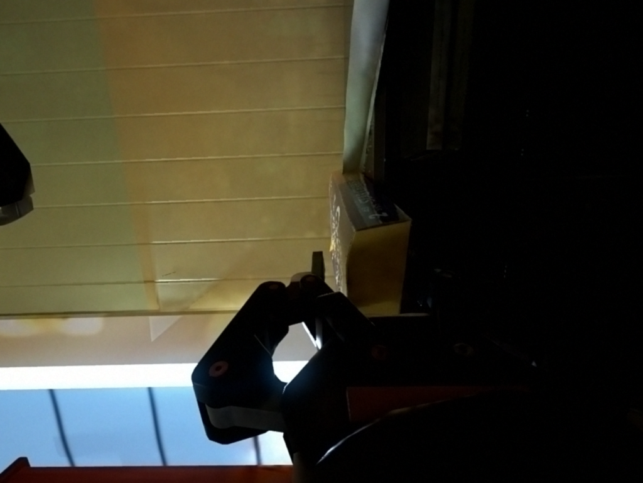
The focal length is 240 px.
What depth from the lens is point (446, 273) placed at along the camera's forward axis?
124mm

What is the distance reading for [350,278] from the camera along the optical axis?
4.96 inches

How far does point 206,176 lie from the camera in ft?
1.566

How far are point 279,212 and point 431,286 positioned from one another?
1.302 ft

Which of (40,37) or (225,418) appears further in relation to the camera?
(40,37)

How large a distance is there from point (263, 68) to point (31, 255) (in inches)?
24.76

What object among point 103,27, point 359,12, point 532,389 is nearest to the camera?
point 532,389

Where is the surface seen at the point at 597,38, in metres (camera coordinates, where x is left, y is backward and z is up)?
(-0.258, -0.223, 0.190)

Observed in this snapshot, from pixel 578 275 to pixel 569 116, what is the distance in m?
0.184

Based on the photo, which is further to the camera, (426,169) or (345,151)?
(426,169)

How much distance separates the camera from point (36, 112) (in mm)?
460

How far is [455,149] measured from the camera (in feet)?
0.933

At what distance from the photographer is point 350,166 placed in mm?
250

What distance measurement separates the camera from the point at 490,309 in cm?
12.2

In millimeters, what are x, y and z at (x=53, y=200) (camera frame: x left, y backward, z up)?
(552, -491, 83)

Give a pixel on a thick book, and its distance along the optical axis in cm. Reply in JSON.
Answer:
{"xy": [380, 222], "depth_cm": 11.4}

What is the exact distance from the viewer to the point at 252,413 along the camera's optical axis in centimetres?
7.0

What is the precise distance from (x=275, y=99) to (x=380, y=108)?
343 millimetres

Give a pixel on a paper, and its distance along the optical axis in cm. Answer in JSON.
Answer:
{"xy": [367, 47], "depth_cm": 15.0}
